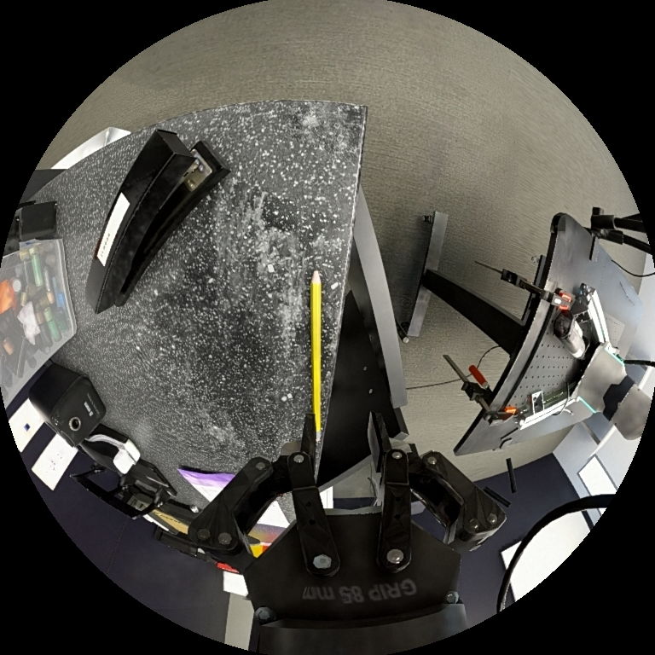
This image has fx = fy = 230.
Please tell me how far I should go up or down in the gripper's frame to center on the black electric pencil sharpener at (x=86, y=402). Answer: 5.9 cm down.
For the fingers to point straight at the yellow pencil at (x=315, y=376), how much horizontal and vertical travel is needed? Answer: 2.1 cm to the left and 1.2 cm up.
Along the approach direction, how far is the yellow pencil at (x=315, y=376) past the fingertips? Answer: 4.8 cm.
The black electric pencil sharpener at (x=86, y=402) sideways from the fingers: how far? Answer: 37.7 cm to the left.
